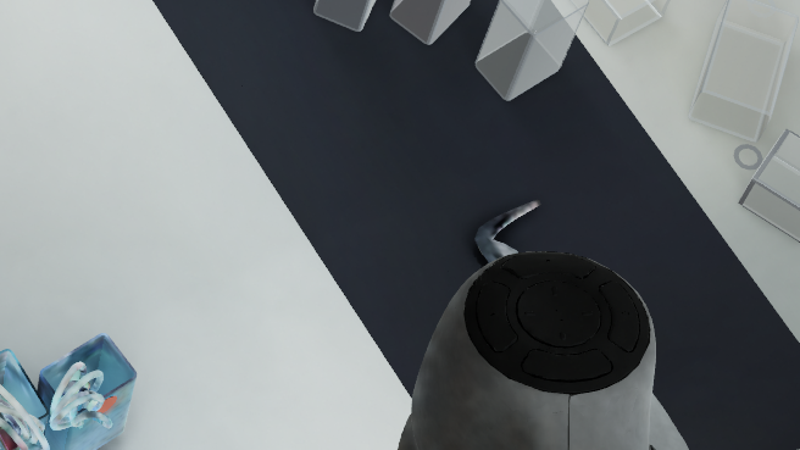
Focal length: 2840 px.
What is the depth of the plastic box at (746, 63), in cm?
166.8
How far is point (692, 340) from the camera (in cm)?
154.3
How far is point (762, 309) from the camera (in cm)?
155.8
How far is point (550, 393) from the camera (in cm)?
102.9
